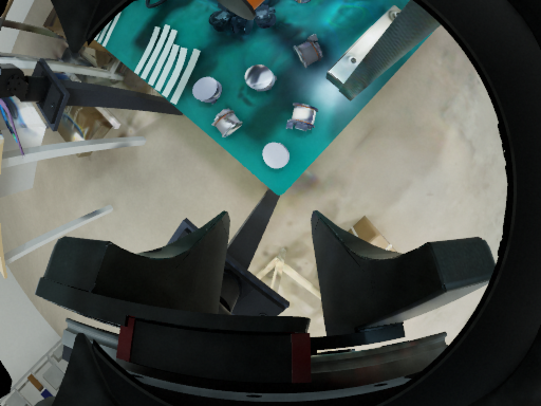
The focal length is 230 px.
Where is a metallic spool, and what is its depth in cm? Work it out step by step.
Position in the image: (229, 121)
Opposite edges: (218, 128), (235, 115)
Apparent size = √((235 - 218)² + (128 - 115)²) = 21 px
Real size ≈ 2.7 cm
Distance from the camera = focal length · real size / apparent size = 230 · 2.7 / 21 = 29.6 cm
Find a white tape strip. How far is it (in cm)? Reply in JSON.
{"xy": [178, 69], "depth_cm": 28.9}
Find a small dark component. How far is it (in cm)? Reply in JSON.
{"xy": [265, 19], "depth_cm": 24.1}
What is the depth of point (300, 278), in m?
1.067
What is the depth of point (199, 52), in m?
0.272
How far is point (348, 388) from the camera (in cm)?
2.8
